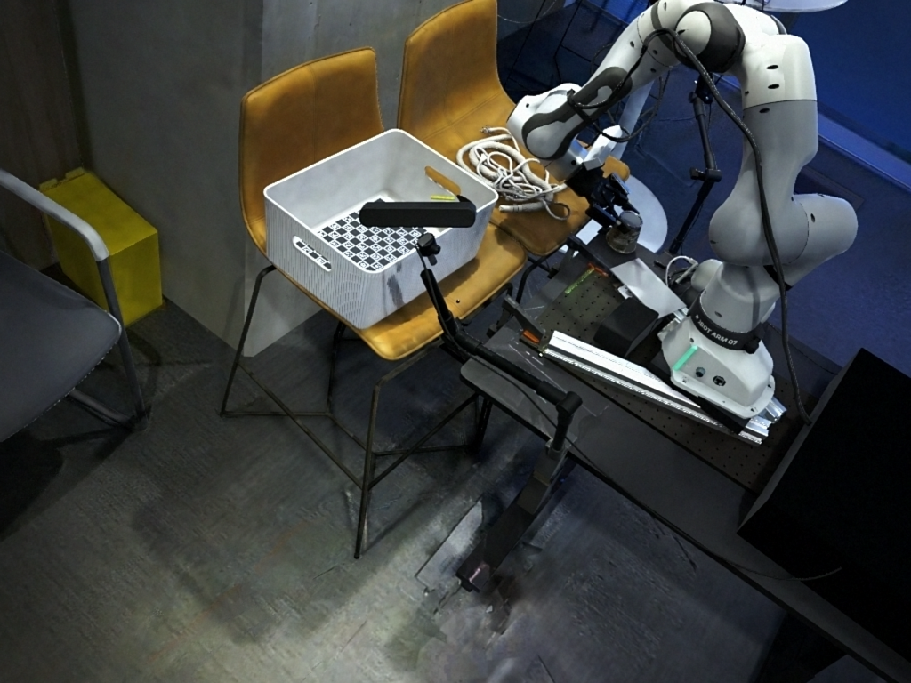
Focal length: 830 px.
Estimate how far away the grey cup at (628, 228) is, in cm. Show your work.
True size ≈ 8.9 cm
Edge pixels: (615, 249), (638, 215)
Size in pixels = sqrt((638 - 615)^2 + (249 - 215)^2) = 41 px
Distance = focal length * true size / size in pixels = 830 * 8.9 / 41 = 180.2 cm
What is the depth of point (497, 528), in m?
2.083
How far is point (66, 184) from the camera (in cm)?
224.2
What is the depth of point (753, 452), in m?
1.547
